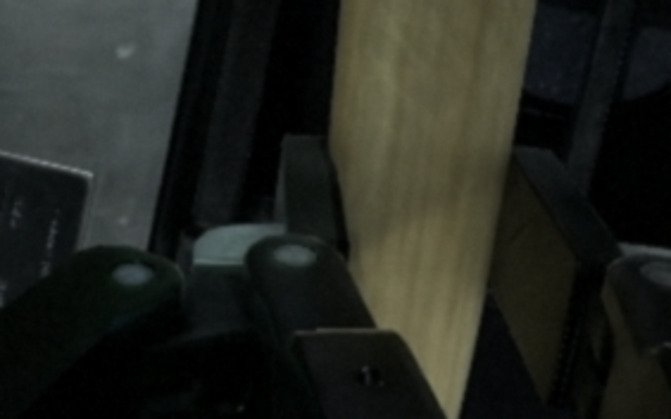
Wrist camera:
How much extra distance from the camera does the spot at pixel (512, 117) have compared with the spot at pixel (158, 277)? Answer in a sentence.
How much farther the spot at pixel (512, 117) is than the spot at pixel (158, 277) from the camera: 4.6 cm.
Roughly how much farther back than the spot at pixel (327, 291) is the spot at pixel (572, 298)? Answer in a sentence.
Relative to the spot at pixel (327, 291), the spot at pixel (572, 298) is further back by 2.2 cm.
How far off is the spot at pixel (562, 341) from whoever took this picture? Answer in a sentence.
From the viewpoint of this photo, the spot at pixel (562, 341) is 14.3 cm away.
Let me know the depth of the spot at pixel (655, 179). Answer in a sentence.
Looking through the camera, the spot at pixel (655, 179) is about 45.8 cm away.
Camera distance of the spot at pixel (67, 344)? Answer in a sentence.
Measured from the camera, the spot at pixel (67, 344) is 10.4 cm away.
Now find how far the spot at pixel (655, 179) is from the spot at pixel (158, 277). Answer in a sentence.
The distance separating the spot at pixel (158, 277) and the spot at pixel (655, 179) is roughly 37.0 cm.
